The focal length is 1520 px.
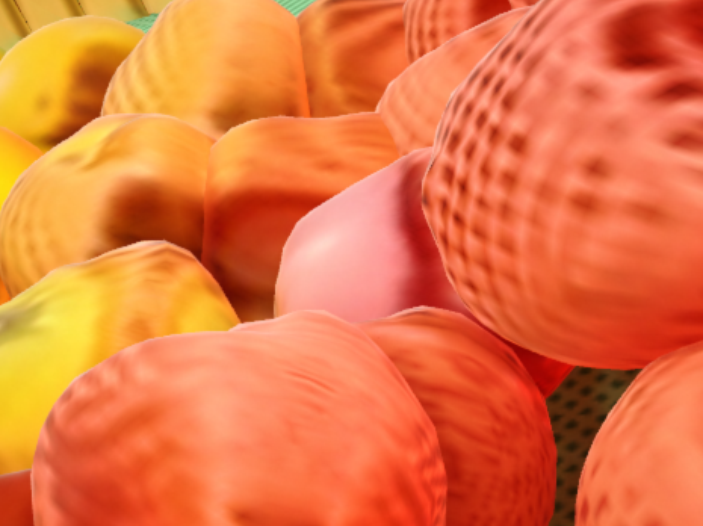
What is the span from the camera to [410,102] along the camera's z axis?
47.4 cm

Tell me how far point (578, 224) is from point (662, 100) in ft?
0.101

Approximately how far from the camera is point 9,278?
0.485 meters

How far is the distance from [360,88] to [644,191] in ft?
0.787

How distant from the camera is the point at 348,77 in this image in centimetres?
54.0

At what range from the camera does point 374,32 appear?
547 millimetres

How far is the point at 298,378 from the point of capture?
0.997 feet

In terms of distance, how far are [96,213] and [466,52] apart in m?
0.123

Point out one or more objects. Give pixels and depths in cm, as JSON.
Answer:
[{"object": "red fruit", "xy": [242, 490], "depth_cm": 28.9}]

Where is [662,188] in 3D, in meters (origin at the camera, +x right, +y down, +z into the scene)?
(0.063, -0.015, 0.309)

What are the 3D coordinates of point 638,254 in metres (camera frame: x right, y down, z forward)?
(0.059, -0.002, 0.315)

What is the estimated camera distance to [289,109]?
54.0 cm

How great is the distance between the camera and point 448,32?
52.2 centimetres

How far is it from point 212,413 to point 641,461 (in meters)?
0.090

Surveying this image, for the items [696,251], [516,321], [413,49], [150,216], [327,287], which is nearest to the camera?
[696,251]

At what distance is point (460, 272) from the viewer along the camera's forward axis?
0.350m

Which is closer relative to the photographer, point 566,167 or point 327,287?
point 566,167

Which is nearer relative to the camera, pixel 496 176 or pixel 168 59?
pixel 496 176
